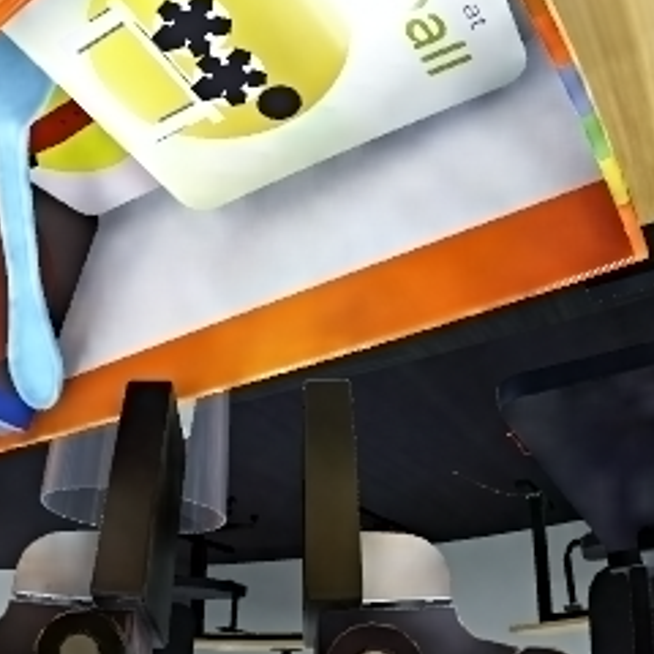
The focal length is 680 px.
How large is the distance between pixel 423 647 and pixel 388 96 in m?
0.127

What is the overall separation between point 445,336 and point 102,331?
1731 millimetres

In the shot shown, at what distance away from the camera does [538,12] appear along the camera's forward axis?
78 mm

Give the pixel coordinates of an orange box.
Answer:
(461, 227)

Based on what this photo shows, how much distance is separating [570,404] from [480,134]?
1.058ft

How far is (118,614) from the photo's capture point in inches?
3.10

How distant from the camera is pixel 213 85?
0.153 m

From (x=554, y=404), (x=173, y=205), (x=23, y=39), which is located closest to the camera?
(x=23, y=39)

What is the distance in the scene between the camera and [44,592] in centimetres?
7.9

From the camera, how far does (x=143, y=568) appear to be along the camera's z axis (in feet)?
0.265

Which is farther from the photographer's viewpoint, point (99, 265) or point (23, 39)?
point (99, 265)

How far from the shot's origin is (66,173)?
21.7cm

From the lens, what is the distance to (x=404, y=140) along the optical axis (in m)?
0.174

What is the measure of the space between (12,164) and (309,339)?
95mm

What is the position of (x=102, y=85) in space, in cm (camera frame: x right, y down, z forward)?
(-5.3, -5.7, 14.9)

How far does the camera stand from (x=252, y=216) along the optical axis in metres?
0.197

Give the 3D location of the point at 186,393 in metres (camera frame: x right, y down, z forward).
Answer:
(-0.038, 0.018, 0.181)

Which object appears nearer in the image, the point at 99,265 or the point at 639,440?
the point at 99,265

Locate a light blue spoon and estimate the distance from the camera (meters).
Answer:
(12, 74), 0.162 meters
